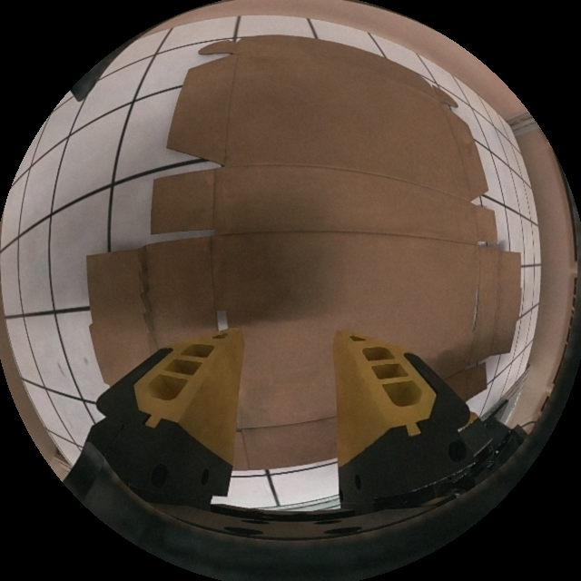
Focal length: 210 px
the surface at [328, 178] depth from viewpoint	134 millimeters
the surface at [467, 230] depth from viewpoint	161 millimeters
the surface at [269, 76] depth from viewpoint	114 millimeters
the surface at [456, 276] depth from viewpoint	163 millimeters
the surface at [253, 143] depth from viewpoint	122 millimeters
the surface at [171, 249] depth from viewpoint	123 millimeters
